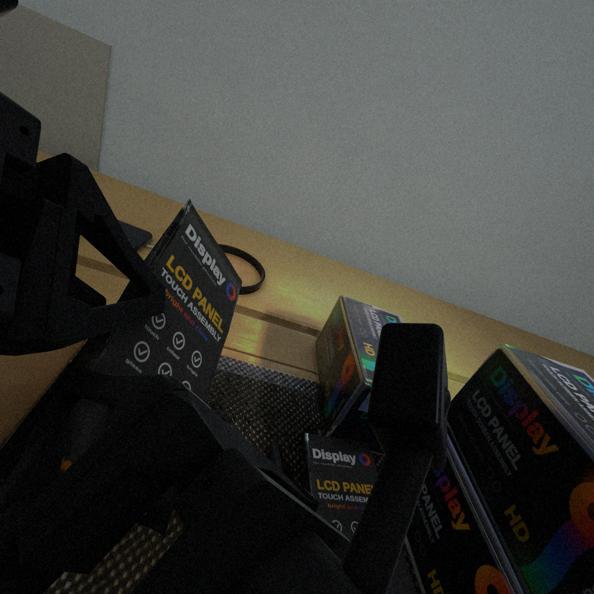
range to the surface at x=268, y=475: 9.5 cm.
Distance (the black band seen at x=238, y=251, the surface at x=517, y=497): 58.1 cm.
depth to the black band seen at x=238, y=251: 69.7 cm.
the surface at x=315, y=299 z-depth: 68.2 cm.
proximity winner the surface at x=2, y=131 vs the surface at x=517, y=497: The surface at x=2, y=131.
